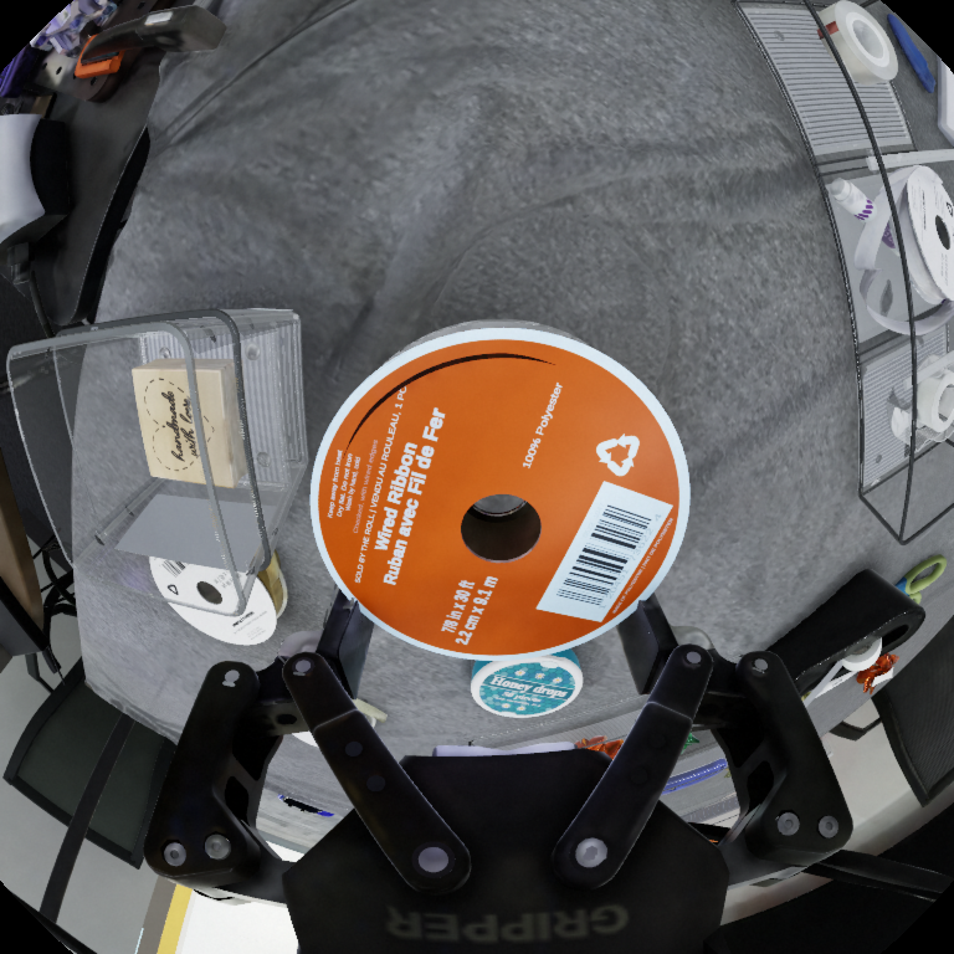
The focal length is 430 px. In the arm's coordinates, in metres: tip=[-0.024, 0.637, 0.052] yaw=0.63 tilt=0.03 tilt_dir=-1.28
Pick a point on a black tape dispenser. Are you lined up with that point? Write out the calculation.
Black tape dispenser: pixel (811, 657)
Spot straight below the gripper: (490, 473)
Error right in the picture ~ 0.259 m
Error up in the picture ~ -0.143 m
Picture right, in the arm's axes = (cos(yaw), sin(yaw)) = (cos(0.63), sin(0.63)) = (0.808, 0.589)
Picture up, in the arm's axes = (-sin(yaw), cos(yaw)) = (-0.589, 0.808)
Move = error right * picture right + error up * picture up = 0.259 * (0.808, 0.589) + (-0.143) * (-0.589, 0.808) = (0.293, 0.037) m
New position = tip + move = (-0.024, 0.637) + (0.293, 0.037) = (0.269, 0.674) m
Distance to move = sqrt(0.293**2 + 0.037**2) = 0.295 m
Lined up (within 0.02 m)? 0.295 >= 0.02, so no
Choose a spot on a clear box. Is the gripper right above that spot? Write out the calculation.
Clear box: pixel (275, 390)
Spot straight below the gripper: (490, 473)
Error right in the picture ~ -0.084 m
Error up in the picture ~ 0.058 m
Picture right, in the arm's axes = (cos(yaw), sin(yaw)) = (cos(0.63), sin(0.63)) = (0.808, 0.589)
Picture up, in the arm's axes = (-sin(yaw), cos(yaw)) = (-0.589, 0.808)
Move = error right * picture right + error up * picture up = -0.084 * (0.808, 0.589) + 0.058 * (-0.589, 0.808) = (-0.102, -0.003) m
New position = tip + move = (-0.024, 0.637) + (-0.102, -0.003) = (-0.126, 0.634) m
Distance to move = sqrt((-0.102)**2 + (-0.003)**2) = 0.102 m
Lined up (within 0.02 m)? 0.102 >= 0.02, so no
